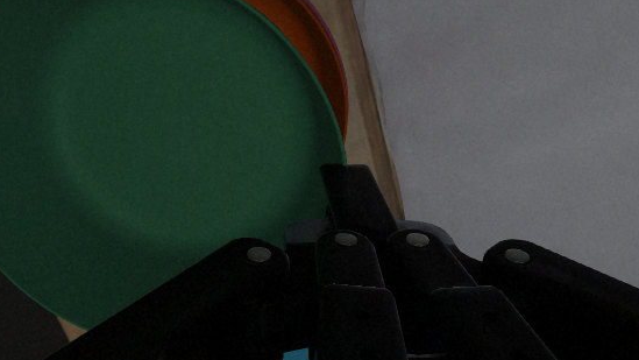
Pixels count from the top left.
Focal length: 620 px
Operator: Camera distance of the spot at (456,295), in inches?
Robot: around 4.1in
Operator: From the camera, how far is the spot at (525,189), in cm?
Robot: around 29.5cm
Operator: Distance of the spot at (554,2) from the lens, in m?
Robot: around 0.262m
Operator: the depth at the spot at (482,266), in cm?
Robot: around 12.8cm
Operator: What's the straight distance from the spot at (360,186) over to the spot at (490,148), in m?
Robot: around 0.150m
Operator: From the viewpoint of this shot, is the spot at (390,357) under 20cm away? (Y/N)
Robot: Y
